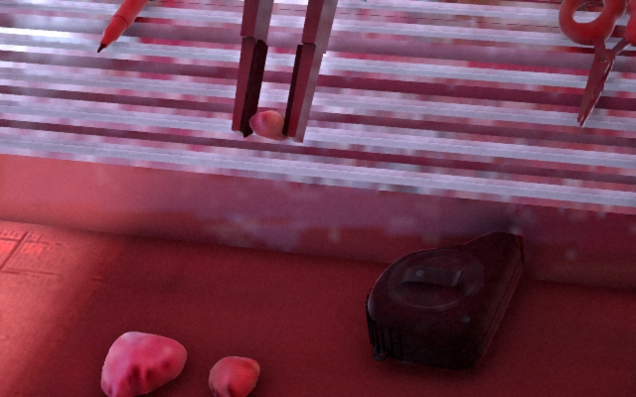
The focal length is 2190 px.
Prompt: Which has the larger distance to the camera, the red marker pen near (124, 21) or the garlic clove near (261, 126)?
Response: The red marker pen.

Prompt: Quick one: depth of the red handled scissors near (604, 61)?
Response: Approximately 113.4 cm.

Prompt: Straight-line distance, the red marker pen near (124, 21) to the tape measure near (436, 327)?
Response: Approximately 32.2 cm.

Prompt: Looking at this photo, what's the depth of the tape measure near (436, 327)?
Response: Approximately 101.0 cm.

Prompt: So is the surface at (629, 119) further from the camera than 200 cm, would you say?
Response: No.

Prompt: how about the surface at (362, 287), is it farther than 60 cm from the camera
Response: Yes.

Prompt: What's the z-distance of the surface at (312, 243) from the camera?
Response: Approximately 111.6 cm.

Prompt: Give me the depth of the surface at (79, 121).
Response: Approximately 117.7 cm.

